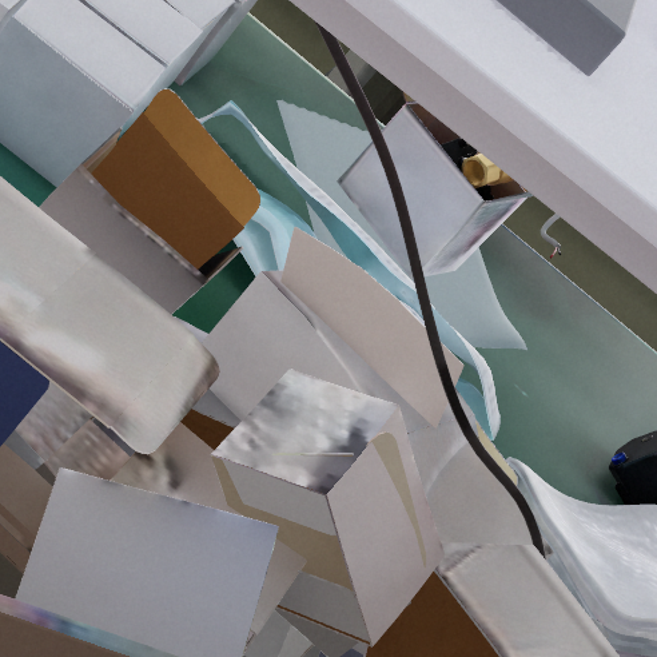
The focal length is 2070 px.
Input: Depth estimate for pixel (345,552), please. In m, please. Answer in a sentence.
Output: The range from the camera to pixel (345,552) is 1.11m.
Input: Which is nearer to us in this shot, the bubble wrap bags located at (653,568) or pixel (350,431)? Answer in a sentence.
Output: Looking at the bubble wrap bags located at (653,568) and pixel (350,431), what sits nearer the lens is pixel (350,431).
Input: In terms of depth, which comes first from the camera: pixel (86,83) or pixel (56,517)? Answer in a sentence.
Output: Measured from the camera, the closer of pixel (86,83) and pixel (56,517) is pixel (56,517).
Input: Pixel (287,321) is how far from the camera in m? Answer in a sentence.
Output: Pixel (287,321) sits 1.34m from the camera.
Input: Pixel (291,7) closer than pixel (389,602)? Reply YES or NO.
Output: NO
